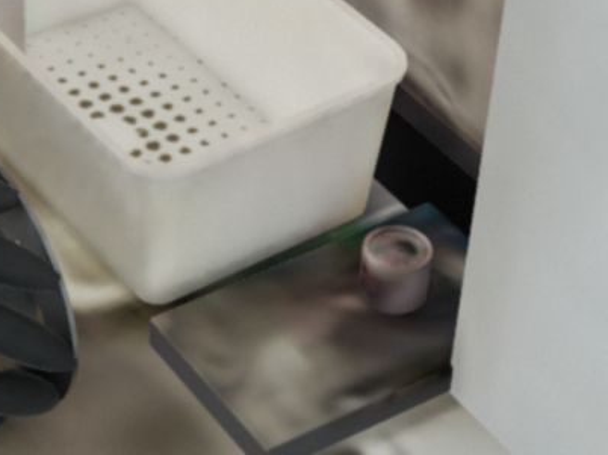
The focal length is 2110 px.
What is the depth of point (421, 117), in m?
1.537
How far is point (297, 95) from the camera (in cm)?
161.1
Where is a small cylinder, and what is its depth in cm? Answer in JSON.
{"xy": [392, 247], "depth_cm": 144.9}
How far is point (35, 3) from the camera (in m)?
1.720
